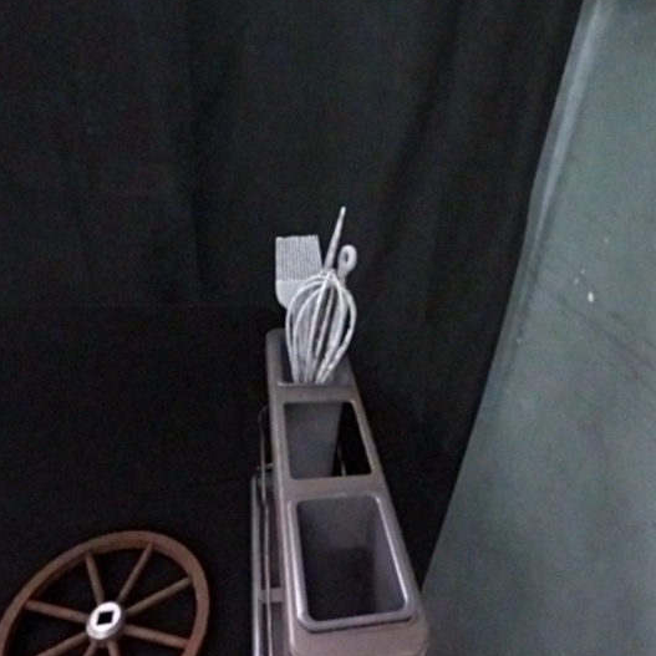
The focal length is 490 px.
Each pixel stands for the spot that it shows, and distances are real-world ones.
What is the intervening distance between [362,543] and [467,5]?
0.552m

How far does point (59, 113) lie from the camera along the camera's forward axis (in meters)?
0.735

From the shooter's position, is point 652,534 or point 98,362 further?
point 98,362

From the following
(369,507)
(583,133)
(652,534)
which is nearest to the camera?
(369,507)

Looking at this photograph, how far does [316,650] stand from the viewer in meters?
0.201

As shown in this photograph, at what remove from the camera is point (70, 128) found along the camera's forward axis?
2.450 feet

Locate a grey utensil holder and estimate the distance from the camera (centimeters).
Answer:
(308, 650), 20.1 centimeters

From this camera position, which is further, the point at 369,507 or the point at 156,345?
the point at 156,345

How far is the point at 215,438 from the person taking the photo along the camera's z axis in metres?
0.526

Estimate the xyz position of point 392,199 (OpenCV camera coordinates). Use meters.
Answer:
(0.092, -0.182, 0.672)

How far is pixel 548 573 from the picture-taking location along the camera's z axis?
57.3 cm

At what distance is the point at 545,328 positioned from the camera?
0.555m

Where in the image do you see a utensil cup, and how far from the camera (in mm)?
(356, 584), 301 mm

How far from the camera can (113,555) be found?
414mm

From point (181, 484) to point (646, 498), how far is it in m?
0.418

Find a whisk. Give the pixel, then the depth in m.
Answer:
(295,359), 0.324 m

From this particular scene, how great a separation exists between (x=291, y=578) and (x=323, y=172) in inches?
23.08

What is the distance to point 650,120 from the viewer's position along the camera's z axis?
399 mm

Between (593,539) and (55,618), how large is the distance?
476 mm

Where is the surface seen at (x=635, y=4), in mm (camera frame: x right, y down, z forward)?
(276, -290, 406)
